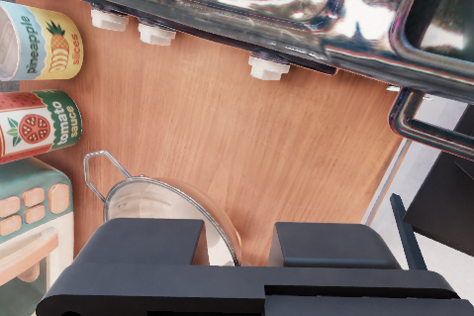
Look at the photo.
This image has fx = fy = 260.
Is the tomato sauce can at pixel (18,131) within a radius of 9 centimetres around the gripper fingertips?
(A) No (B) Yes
(A) No

